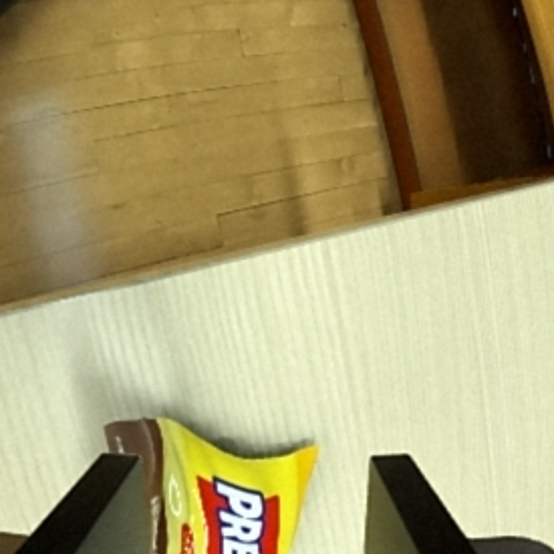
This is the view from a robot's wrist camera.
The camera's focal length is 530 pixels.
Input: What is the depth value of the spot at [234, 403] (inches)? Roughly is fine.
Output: 9 inches.
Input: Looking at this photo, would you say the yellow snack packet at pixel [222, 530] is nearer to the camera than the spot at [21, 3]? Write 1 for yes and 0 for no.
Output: 1
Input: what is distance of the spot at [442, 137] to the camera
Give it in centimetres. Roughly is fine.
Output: 101 centimetres.
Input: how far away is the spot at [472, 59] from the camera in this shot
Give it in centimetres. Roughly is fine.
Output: 104 centimetres.
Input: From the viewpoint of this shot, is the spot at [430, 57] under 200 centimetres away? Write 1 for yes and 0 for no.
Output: 1
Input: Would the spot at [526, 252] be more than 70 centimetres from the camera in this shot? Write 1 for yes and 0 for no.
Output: 0
